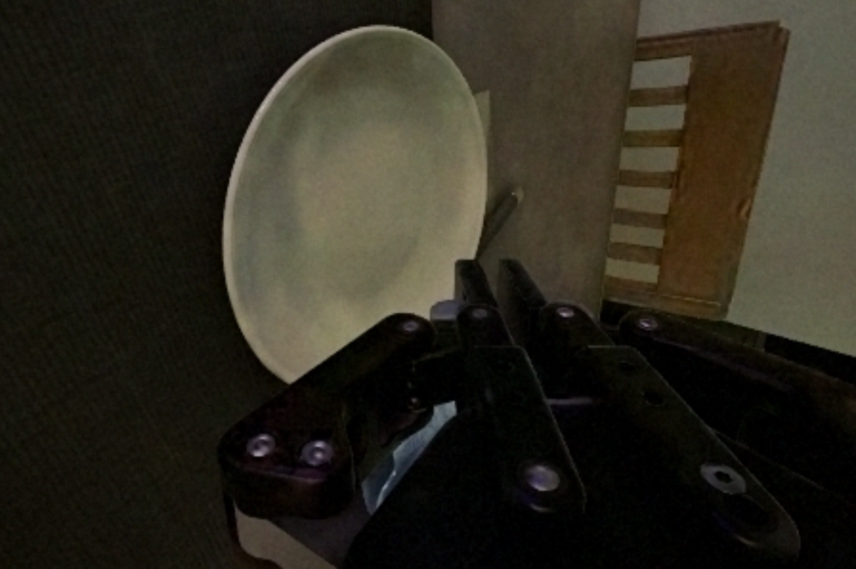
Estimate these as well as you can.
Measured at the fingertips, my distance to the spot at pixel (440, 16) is 20.5 centimeters.
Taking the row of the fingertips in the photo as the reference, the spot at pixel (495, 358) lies below it.
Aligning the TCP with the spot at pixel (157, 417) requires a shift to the left.
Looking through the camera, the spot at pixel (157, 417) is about 21.2 centimeters away.
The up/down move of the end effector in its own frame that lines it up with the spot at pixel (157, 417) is 7.4 centimeters down.
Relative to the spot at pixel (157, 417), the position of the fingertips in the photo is higher.
